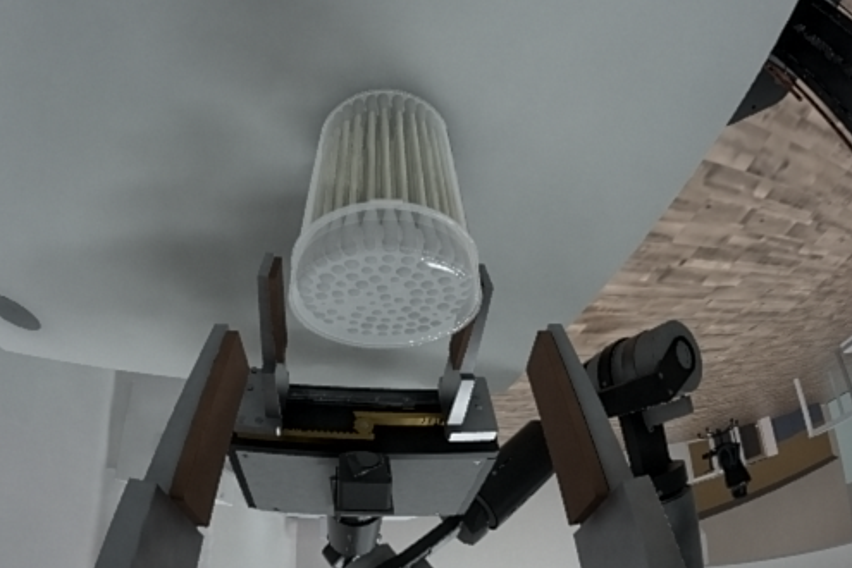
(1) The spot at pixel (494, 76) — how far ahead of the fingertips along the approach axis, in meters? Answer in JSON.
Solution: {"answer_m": 0.08}
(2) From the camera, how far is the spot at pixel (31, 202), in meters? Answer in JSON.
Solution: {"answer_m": 0.18}
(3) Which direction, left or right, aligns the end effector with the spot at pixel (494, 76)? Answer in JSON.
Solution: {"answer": "right"}
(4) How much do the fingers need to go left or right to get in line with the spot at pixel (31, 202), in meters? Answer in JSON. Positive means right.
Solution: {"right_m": -0.20}
